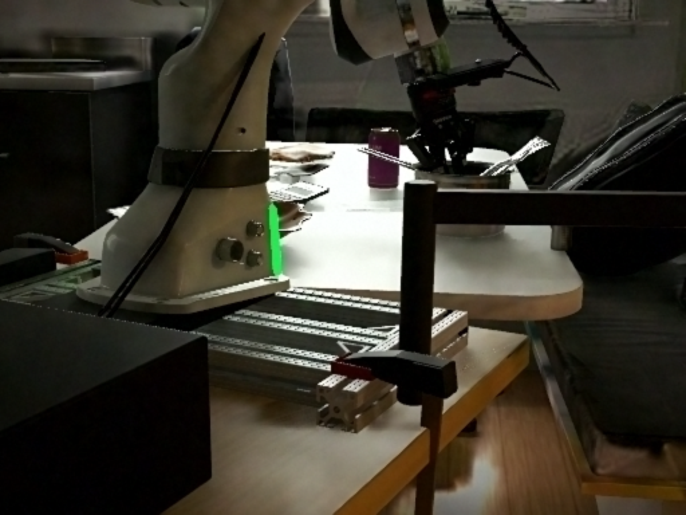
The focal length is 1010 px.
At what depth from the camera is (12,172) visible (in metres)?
2.933

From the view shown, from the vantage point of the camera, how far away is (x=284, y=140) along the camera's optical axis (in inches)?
128.75

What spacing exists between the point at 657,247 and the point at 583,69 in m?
1.362

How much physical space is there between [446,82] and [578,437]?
1.930 feet

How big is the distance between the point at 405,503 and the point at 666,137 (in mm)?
1007

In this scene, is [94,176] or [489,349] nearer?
[489,349]

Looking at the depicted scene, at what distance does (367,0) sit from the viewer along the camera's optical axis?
60.42 inches

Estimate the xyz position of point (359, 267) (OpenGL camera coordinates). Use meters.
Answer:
(0.024, -0.014, -1.448)

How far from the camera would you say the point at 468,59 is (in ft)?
11.304

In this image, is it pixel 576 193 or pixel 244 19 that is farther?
pixel 244 19

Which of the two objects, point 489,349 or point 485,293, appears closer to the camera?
point 489,349

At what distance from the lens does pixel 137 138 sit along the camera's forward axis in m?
3.327

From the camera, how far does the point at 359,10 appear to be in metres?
1.525

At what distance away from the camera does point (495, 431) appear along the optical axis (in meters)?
2.725

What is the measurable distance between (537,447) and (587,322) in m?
0.792

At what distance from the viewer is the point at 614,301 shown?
2080 millimetres

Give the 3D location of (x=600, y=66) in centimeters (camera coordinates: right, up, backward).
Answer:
(87.0, 64.4, -339.6)
